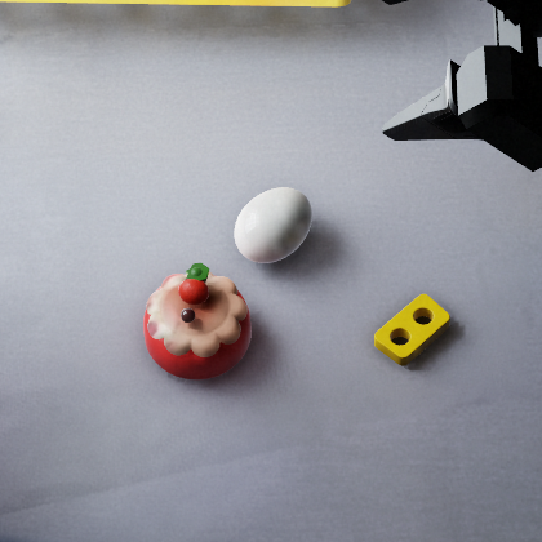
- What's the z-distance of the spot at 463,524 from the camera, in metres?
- approx. 1.6 m
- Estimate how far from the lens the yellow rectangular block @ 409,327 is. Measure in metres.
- approx. 1.7 m
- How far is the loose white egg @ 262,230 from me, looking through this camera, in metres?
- approx. 1.7 m
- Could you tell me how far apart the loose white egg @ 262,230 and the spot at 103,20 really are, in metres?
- approx. 0.2 m
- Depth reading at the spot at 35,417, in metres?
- approx. 1.7 m
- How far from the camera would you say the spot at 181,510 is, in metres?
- approx. 1.6 m
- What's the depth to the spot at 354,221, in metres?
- approx. 1.8 m
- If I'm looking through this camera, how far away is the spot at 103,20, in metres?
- approx. 1.8 m
